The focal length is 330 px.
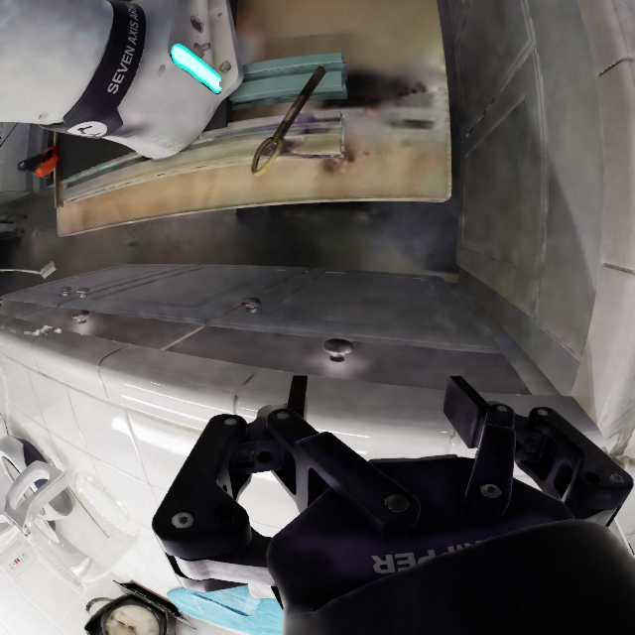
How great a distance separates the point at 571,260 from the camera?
0.252 metres

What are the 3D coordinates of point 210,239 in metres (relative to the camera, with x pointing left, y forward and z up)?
(0.421, 1.213, 0.307)

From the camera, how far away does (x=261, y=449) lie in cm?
10.7

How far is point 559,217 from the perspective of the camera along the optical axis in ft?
0.904

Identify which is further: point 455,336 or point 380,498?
point 455,336

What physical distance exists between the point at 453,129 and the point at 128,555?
141.5cm

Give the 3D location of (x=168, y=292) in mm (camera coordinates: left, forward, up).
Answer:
(324, 655, 55)

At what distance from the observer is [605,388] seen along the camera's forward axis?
0.548ft

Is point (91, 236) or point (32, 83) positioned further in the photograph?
point (91, 236)

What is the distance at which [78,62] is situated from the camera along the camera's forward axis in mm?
124

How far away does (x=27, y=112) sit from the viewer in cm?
12.7

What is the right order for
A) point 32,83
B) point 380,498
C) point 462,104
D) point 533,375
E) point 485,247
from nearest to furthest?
1. point 380,498
2. point 32,83
3. point 533,375
4. point 485,247
5. point 462,104

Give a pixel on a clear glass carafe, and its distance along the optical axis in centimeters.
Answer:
(57, 512), 24.8 centimeters

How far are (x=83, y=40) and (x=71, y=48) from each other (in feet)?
0.033

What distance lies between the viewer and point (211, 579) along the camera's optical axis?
2.42 inches

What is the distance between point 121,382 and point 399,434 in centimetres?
24.1

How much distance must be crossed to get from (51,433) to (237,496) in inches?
18.04

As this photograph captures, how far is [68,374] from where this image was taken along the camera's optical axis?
28.7cm
